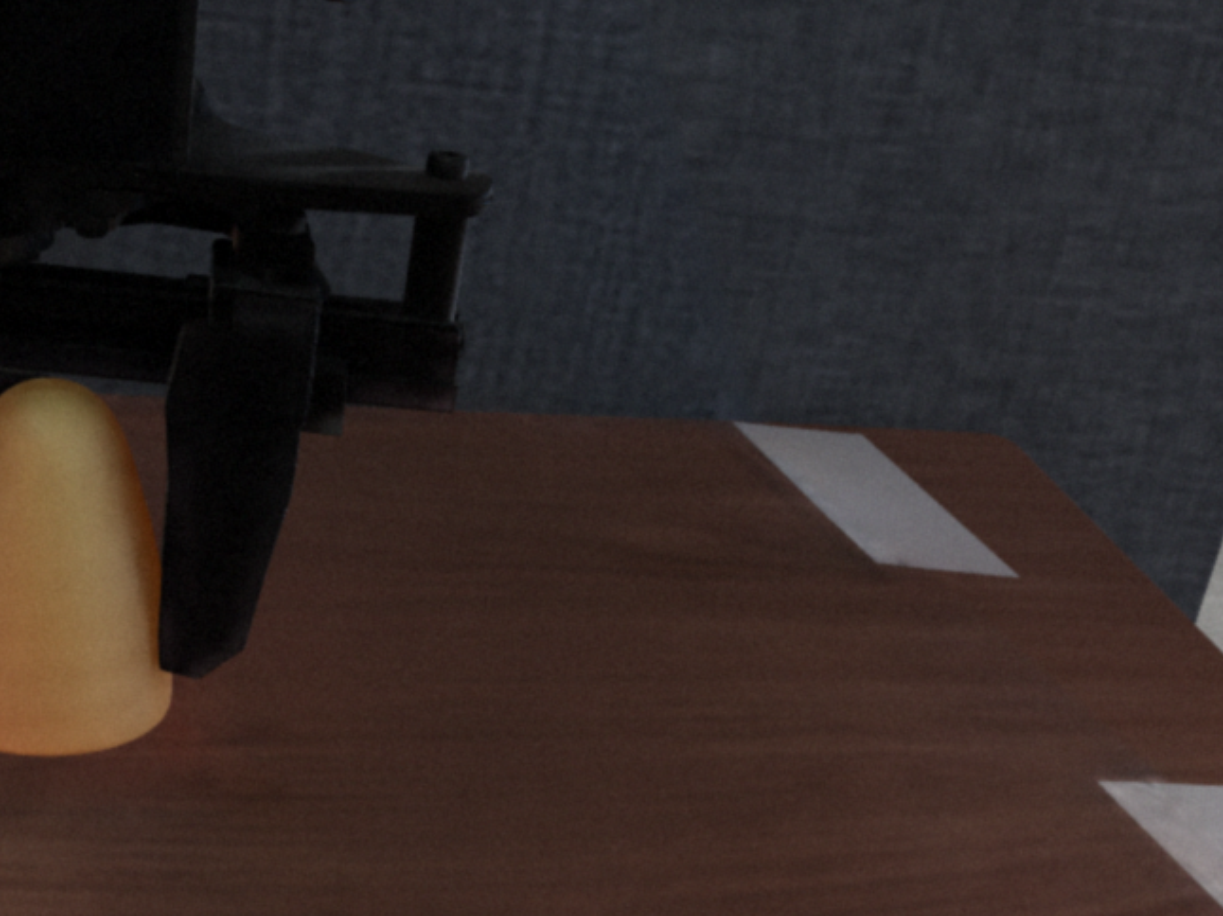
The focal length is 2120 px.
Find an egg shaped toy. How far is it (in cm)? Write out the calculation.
Location: (46, 534)
Edges: (38, 378), (38, 755)
Apparent size = 755 - 378 = 377 px
Real size ≈ 4.7 cm
Distance = focal length * real size / apparent size = 2120 * 4.7 / 377 = 26.4 cm
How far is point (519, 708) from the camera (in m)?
0.442
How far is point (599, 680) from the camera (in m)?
0.458
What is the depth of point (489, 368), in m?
0.589
